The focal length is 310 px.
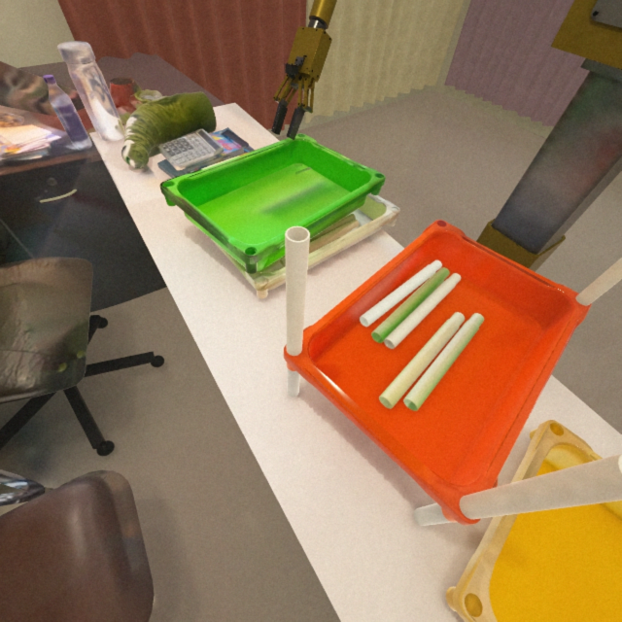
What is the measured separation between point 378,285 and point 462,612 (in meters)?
0.433

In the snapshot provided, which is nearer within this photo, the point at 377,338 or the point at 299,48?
the point at 377,338

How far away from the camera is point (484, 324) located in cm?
58.7

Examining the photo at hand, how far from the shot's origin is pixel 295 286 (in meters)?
0.319

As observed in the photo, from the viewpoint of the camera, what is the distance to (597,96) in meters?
0.593

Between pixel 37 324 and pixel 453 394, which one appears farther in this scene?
pixel 37 324

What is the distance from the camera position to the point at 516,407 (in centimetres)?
42.2

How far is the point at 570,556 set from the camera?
44.6 centimetres

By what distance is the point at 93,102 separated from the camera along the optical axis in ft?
3.145

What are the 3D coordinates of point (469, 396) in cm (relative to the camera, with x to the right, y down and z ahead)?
(25.3, 13.6, 50.0)

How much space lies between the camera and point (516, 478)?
1.451ft

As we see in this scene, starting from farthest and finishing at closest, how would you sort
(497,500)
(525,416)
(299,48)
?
(299,48), (525,416), (497,500)

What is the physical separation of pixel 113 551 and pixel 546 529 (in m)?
0.799

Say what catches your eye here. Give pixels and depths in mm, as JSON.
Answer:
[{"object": "grey calculator", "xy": [190, 145], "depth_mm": 941}, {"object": "clear jar", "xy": [81, 68], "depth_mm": 895}, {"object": "green curved decoration", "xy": [140, 137], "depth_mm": 946}, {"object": "office chair", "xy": [32, 312], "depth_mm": 892}, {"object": "green tray", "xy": [233, 206], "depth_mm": 774}, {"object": "white tube", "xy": [298, 266], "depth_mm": 297}]

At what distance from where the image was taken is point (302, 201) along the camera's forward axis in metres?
0.814

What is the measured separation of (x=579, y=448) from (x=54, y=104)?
152.3 cm

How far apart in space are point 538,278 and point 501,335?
0.126 m

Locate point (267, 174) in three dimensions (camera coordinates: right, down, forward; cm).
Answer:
(-12.0, -37.8, 86.7)
